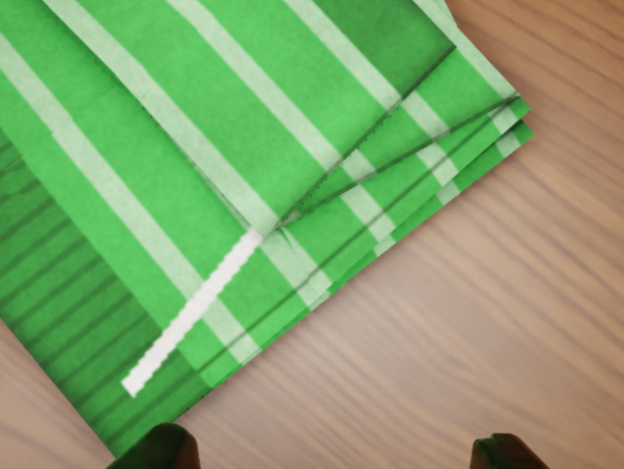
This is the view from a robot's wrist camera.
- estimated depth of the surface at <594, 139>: 0.268 m.
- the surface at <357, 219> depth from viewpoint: 0.234 m.
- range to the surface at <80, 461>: 0.239 m.
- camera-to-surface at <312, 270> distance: 0.232 m.
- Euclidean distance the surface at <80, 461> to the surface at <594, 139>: 0.196 m.
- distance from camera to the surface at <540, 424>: 0.249 m.
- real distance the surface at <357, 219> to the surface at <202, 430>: 0.080 m.
